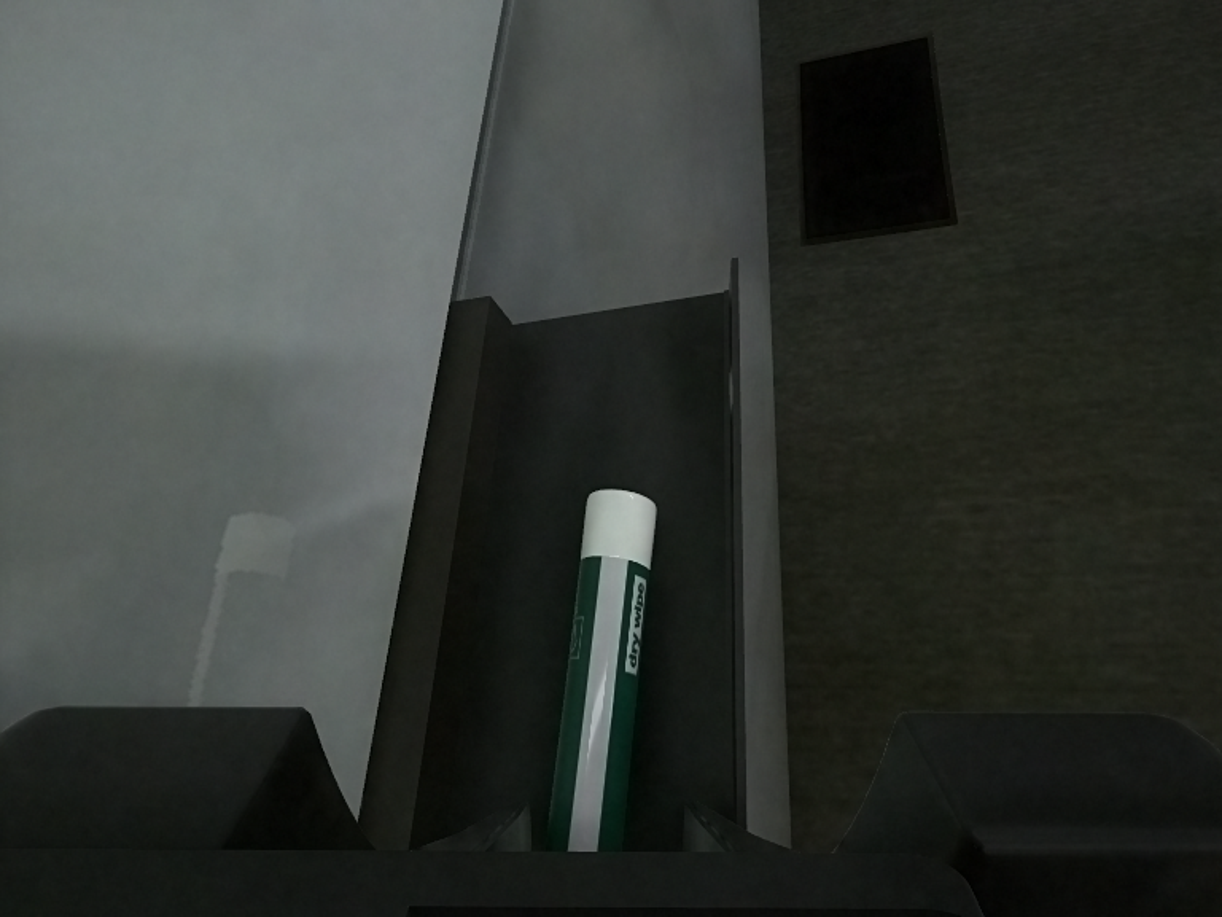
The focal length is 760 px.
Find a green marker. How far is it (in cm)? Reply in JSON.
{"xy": [616, 570], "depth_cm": 16.9}
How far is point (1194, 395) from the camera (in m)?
1.012
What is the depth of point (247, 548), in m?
0.139
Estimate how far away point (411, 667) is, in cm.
17.7
